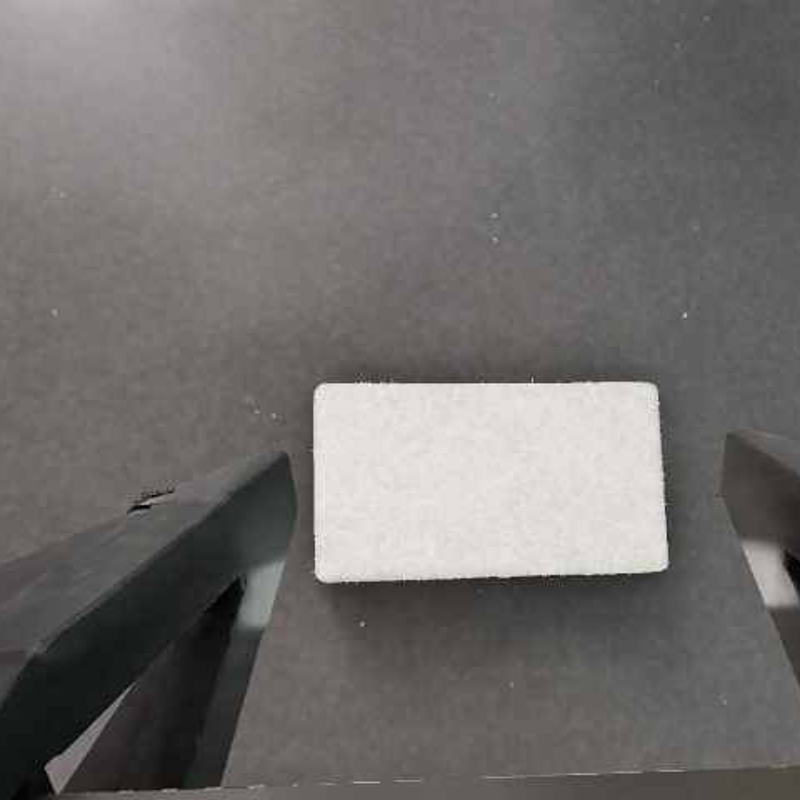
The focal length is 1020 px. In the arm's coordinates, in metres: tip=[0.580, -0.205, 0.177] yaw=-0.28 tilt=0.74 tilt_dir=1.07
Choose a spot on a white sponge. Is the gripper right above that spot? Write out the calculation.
White sponge: at (540, 442)
Going straight down, the gripper lands at: (410, 507)
Offset right in the image ≈ 0.041 m
Offset up in the image ≈ 0.018 m
Image right, in the arm's axes = (cos(yaw), sin(yaw)) = (cos(-0.28), sin(-0.28)) = (0.961, -0.276)
Image up, in the arm's axes = (-sin(yaw), cos(yaw)) = (0.276, 0.961)
Move = offset right * image right + offset up * image up = 0.041 * (0.961, -0.276) + 0.018 * (0.276, 0.961) = (0.044, 0.006) m
Goal = tip + move = (0.580, -0.205) + (0.044, 0.006) = (0.624, -0.199) m
Distance to move = sqrt(0.044^2 + 0.006^2) = 0.044 m
Lined up (within 0.02 m)? 0.044 >= 0.02, so no
